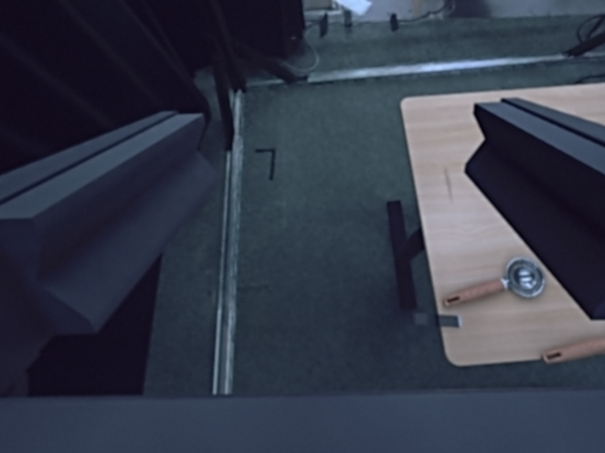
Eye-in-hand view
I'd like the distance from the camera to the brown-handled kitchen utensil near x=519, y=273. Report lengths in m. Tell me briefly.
The camera sees the brown-handled kitchen utensil near x=519, y=273 at a depth of 0.59 metres.
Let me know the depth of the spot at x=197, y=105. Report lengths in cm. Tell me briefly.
The spot at x=197, y=105 sits 146 centimetres from the camera.
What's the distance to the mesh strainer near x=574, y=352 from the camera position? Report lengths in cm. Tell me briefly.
Relative to the camera, the mesh strainer near x=574, y=352 sits at a depth of 53 centimetres.
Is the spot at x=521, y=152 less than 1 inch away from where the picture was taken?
No.
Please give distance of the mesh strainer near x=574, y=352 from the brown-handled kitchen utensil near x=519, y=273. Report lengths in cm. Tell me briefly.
From the mesh strainer near x=574, y=352 to the brown-handled kitchen utensil near x=519, y=273 it is 15 centimetres.
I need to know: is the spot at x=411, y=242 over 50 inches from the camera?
No.
